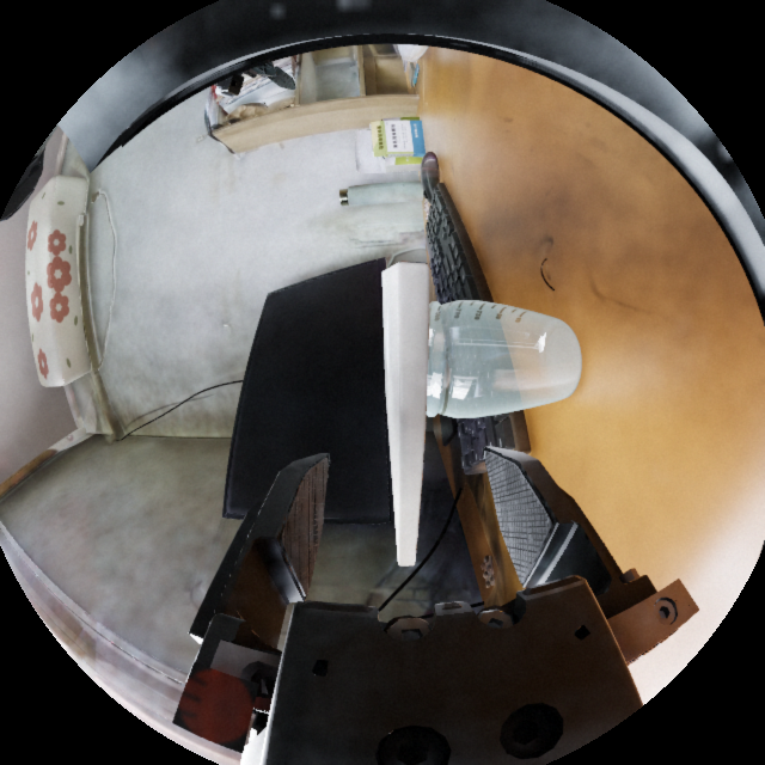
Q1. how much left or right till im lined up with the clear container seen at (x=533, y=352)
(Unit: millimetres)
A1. right: 66 mm

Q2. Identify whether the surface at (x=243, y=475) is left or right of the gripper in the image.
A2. left

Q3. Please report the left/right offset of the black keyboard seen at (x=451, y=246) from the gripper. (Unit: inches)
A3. right: 3.1 in

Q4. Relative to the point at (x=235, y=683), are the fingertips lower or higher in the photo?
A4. higher

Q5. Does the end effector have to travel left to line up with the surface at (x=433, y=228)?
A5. no

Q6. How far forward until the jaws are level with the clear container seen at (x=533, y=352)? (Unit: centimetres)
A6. roughly 4.1 cm

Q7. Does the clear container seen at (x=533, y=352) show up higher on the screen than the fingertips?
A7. yes

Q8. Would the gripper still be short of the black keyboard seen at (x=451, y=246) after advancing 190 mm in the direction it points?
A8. yes

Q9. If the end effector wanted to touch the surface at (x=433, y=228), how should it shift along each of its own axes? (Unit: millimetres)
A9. right: 69 mm, up: 158 mm, forward: 393 mm

